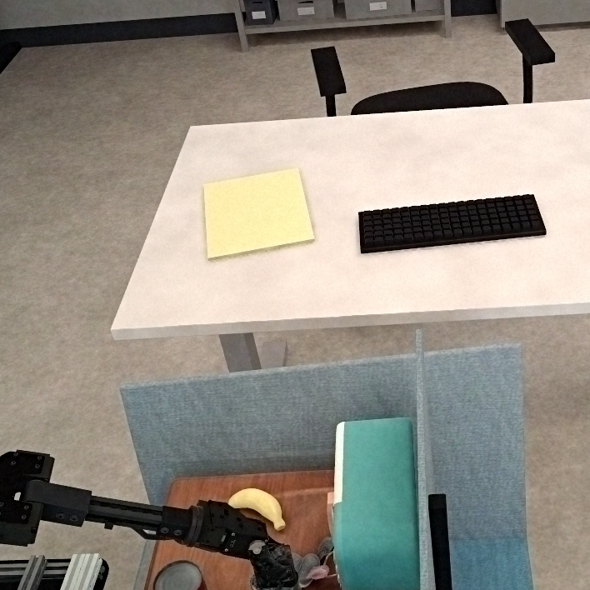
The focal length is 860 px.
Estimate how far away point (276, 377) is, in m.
1.30
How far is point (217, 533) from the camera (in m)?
0.97
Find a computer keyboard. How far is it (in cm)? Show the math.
Position in the image: (518, 221)
Edge pixels: (359, 232), (540, 214)
Apparent span = sqrt((540 - 359)**2 + (232 - 214)**2) = 182 px
True span ~ 35.7 cm
Depth = focal length * true span / apparent span = 860 * 35.7 / 182 = 168.7 cm
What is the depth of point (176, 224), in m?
1.78
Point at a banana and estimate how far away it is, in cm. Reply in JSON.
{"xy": [273, 509], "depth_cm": 124.4}
